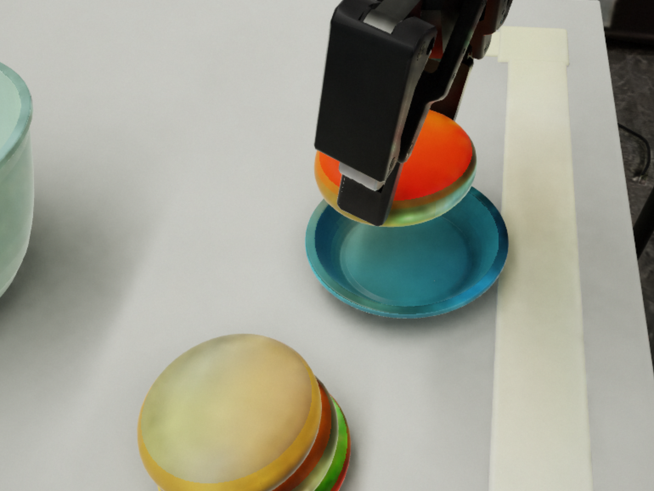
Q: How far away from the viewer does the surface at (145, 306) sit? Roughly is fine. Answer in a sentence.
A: Looking through the camera, the surface at (145, 306) is about 0.36 m away.
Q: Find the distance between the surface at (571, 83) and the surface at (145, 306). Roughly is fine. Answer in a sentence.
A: The estimated distance from the surface at (145, 306) to the surface at (571, 83) is 0.29 m.
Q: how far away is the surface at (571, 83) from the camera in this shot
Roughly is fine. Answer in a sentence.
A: The distance between the lens and the surface at (571, 83) is 0.48 m.
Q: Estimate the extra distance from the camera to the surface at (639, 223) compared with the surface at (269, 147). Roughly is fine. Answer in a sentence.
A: The depth gap between the surface at (269, 147) and the farther surface at (639, 223) is 0.59 m.
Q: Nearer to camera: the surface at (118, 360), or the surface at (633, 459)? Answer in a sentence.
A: Out of the surface at (118, 360) and the surface at (633, 459), closest to the camera is the surface at (633, 459).
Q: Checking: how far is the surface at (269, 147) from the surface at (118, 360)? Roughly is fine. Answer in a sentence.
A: The vector from the surface at (269, 147) to the surface at (118, 360) has a length of 0.16 m.
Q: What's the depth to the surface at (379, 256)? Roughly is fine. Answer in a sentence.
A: Along the camera's viewing axis, the surface at (379, 256) is 0.37 m out.
